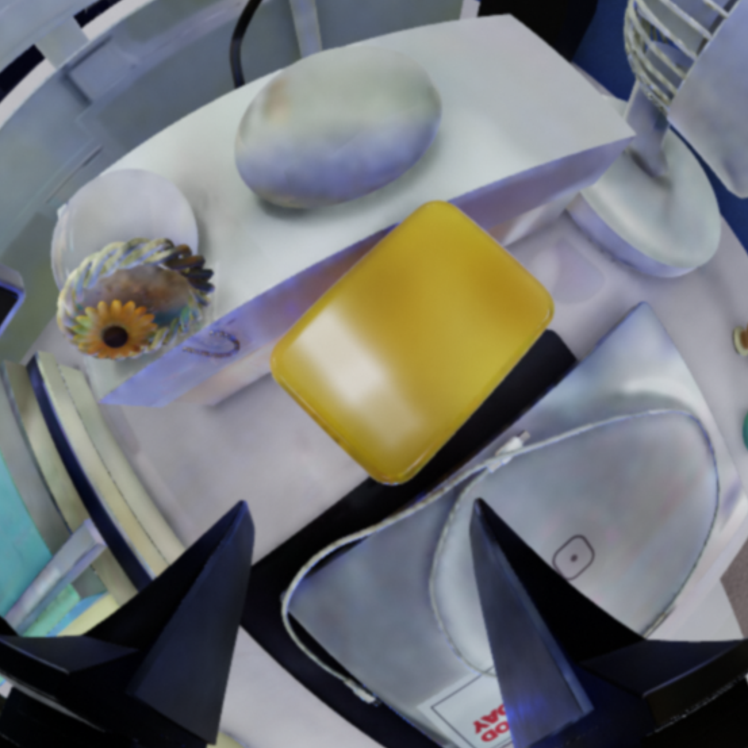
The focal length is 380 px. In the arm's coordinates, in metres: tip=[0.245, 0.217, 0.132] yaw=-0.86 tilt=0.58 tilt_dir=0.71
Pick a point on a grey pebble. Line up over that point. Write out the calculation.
Grey pebble: pixel (322, 131)
Going straight down, the gripper lands at: (371, 461)
Gap right in the picture ~ -0.009 m
Gap up in the picture ~ 0.116 m
Picture right, in the arm's axes = (cos(yaw), sin(yaw)) = (cos(-0.86), sin(-0.86)) = (0.652, -0.758)
Picture up, in the arm's axes = (-sin(yaw), cos(yaw)) = (0.758, 0.652)
Move = gap right * picture right + gap up * picture up = -0.009 * (0.652, -0.758) + 0.116 * (0.758, 0.652) = (0.082, 0.082) m
New position = tip + move = (0.245, 0.217) + (0.082, 0.082) = (0.327, 0.299) m
Distance to move = sqrt(0.082**2 + 0.082**2) = 0.116 m
Lined up before moving (within 0.02 m)? 0.116 >= 0.02, so no
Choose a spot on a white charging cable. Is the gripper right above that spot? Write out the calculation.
White charging cable: pixel (364, 693)
Going straight down, the gripper lands at: (371, 461)
Gap right in the picture ~ -0.013 m
Gap up in the picture ~ -0.180 m
Picture right, in the arm's axes = (cos(yaw), sin(yaw)) = (cos(-0.86), sin(-0.86)) = (0.652, -0.758)
Picture up, in the arm's axes = (-sin(yaw), cos(yaw)) = (0.758, 0.652)
Move = gap right * picture right + gap up * picture up = -0.013 * (0.652, -0.758) + (-0.180) * (0.758, 0.652) = (-0.145, -0.108) m
New position = tip + move = (0.245, 0.217) + (-0.145, -0.108) = (0.100, 0.109) m
Distance to move = sqrt((-0.145)**2 + (-0.108)**2) = 0.181 m
Lined up (within 0.02 m)? 0.181 >= 0.02, so no
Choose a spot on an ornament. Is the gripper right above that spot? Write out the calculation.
Ornament: pixel (121, 272)
Going straight down, the gripper lands at: (371, 461)
Gap right in the picture ~ -0.070 m
Gap up in the picture ~ 0.072 m
Picture right, in the arm's axes = (cos(yaw), sin(yaw)) = (cos(-0.86), sin(-0.86)) = (0.652, -0.758)
Picture up, in the arm's axes = (-sin(yaw), cos(yaw)) = (0.758, 0.652)
Move = gap right * picture right + gap up * picture up = -0.070 * (0.652, -0.758) + 0.072 * (0.758, 0.652) = (0.009, 0.100) m
New position = tip + move = (0.245, 0.217) + (0.009, 0.100) = (0.254, 0.317) m
Distance to move = sqrt(0.009**2 + 0.100**2) = 0.100 m
Lined up (within 0.02 m)? 0.100 >= 0.02, so no
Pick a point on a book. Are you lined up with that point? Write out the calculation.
Book: pixel (61, 495)
Going straight down, the gripper lands at: (371, 461)
Gap right in the picture ~ -0.201 m
Gap up in the picture ~ -0.022 m
Picture right, in the arm's axes = (cos(yaw), sin(yaw)) = (cos(-0.86), sin(-0.86)) = (0.652, -0.758)
Picture up, in the arm's axes = (-sin(yaw), cos(yaw)) = (0.758, 0.652)
Move = gap right * picture right + gap up * picture up = -0.201 * (0.652, -0.758) + (-0.022) * (0.758, 0.652) = (-0.148, 0.138) m
New position = tip + move = (0.245, 0.217) + (-0.148, 0.138) = (0.097, 0.355) m
Distance to move = sqrt((-0.148)**2 + 0.138**2) = 0.202 m
Lined up (within 0.02 m)? 0.202 >= 0.02, so no
